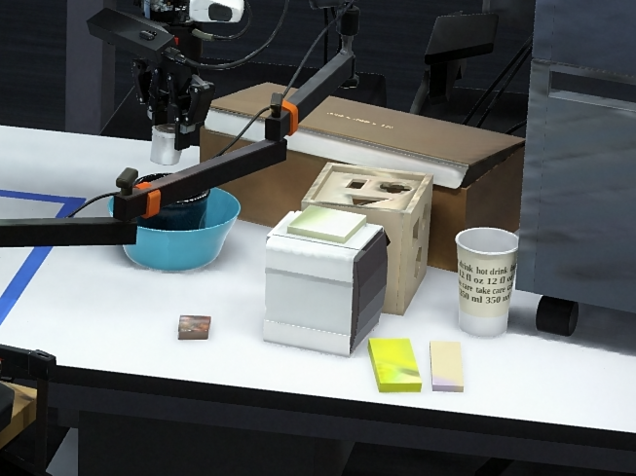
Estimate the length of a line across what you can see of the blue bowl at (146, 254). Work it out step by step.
Actual size ~ 15.5 cm
Edges: (136, 263), (239, 211)
Size in the image = sqrt((239 - 136)**2 + (263 - 211)**2) = 115 px
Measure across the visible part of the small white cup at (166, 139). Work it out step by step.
Actual size ~ 5.7 cm
Edges: (166, 123), (166, 165)
Size in the image = 165 - 123 = 42 px
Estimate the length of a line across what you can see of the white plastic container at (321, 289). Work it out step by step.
Actual size ~ 14.2 cm
Edges: (311, 350), (330, 241)
Size in the image = sqrt((330 - 311)**2 + (350 - 241)**2) = 111 px
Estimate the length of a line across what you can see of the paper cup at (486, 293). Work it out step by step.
Actual size ~ 13.9 cm
Edges: (486, 228), (486, 336)
Size in the image = 336 - 228 = 108 px
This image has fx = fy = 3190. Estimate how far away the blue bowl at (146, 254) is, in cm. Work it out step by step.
Distance from the camera = focal length * actual size / size in the image = 3190 * 15.5 / 115 = 430.0 cm
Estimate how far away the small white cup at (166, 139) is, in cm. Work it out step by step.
Distance from the camera = focal length * actual size / size in the image = 3190 * 5.7 / 42 = 432.9 cm
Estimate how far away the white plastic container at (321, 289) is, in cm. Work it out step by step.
Distance from the camera = focal length * actual size / size in the image = 3190 * 14.2 / 111 = 408.1 cm
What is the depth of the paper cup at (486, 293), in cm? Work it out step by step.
Distance from the camera = focal length * actual size / size in the image = 3190 * 13.9 / 108 = 410.6 cm
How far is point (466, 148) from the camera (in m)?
4.23
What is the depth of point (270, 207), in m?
4.32
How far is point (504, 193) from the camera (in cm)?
428.7
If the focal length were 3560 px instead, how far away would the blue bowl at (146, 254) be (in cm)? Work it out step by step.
Distance from the camera = focal length * actual size / size in the image = 3560 * 15.5 / 115 = 479.8 cm
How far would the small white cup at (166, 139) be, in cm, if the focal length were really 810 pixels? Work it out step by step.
Distance from the camera = focal length * actual size / size in the image = 810 * 5.7 / 42 = 109.9 cm
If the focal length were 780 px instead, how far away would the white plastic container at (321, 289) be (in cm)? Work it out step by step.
Distance from the camera = focal length * actual size / size in the image = 780 * 14.2 / 111 = 99.8 cm
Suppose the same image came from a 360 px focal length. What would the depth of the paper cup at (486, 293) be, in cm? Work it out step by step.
Distance from the camera = focal length * actual size / size in the image = 360 * 13.9 / 108 = 46.3 cm
